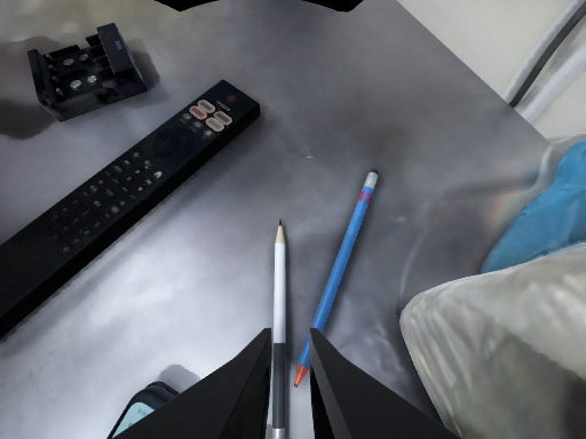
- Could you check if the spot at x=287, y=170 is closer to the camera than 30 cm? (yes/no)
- yes
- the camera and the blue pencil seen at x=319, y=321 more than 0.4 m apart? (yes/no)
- no
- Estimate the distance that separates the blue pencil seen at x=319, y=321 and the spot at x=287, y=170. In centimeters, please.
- approx. 11.4 cm
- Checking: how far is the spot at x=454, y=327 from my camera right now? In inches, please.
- approx. 3.8 in
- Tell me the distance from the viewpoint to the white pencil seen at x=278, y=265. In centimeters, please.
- approx. 17.6 cm
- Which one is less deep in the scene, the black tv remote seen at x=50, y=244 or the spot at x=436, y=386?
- the spot at x=436, y=386
